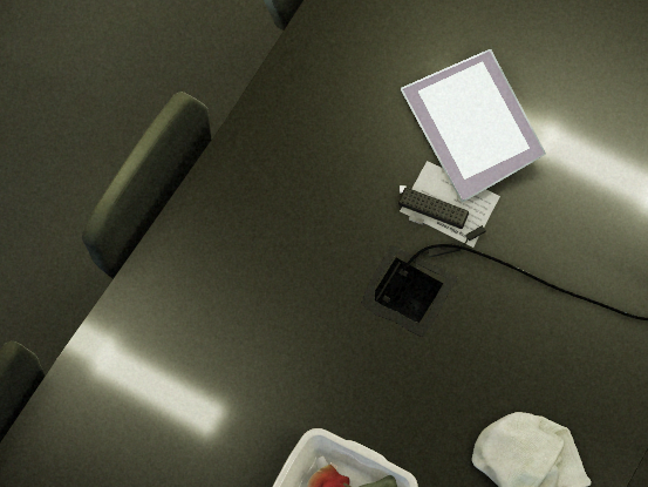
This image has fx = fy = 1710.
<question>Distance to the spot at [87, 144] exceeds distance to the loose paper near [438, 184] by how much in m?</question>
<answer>Depth difference is 0.90 m.</answer>
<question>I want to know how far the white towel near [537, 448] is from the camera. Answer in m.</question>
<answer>About 3.60 m.</answer>
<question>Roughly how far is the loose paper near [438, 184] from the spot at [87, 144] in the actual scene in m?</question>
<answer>I'd say 1.30 m.</answer>
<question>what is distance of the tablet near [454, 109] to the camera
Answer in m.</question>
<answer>About 3.91 m.</answer>
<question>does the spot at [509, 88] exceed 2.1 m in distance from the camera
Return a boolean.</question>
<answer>true</answer>
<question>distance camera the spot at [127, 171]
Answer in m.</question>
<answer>Approximately 3.78 m.</answer>
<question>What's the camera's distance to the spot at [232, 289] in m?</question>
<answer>Around 3.83 m.</answer>
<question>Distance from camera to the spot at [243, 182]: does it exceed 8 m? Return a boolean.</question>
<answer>false</answer>
